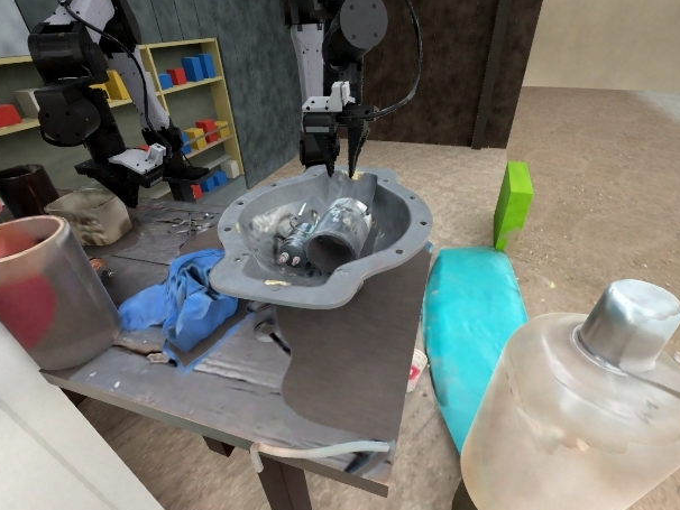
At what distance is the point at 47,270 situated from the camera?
371mm

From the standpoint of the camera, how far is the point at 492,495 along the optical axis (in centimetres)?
62.3

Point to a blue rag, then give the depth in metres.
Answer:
(205, 308), 0.442 metres

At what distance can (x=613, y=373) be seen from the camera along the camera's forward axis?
45.1 cm

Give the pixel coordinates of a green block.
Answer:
[515, 216]

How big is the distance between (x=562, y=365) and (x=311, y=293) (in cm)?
38.2

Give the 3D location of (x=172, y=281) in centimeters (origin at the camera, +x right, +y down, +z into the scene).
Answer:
(-23.9, 3.8, 47.5)

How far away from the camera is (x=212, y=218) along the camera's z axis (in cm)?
76.0

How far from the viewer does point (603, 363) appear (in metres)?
0.460

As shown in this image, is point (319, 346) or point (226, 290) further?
point (319, 346)

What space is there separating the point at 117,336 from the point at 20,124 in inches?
48.32

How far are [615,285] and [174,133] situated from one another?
99.2cm

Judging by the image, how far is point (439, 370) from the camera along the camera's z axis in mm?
1196

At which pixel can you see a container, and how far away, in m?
[645,327], 0.412 m

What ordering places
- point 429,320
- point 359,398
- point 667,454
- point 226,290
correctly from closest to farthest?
point 226,290 → point 359,398 → point 667,454 → point 429,320

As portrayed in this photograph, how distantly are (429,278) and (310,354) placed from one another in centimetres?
128.1

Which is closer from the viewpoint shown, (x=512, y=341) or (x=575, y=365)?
(x=575, y=365)

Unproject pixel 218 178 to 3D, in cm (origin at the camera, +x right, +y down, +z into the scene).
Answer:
(-81.6, -51.0, 224.8)

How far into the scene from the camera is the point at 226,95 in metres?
2.147

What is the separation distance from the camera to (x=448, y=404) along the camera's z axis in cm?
109.8
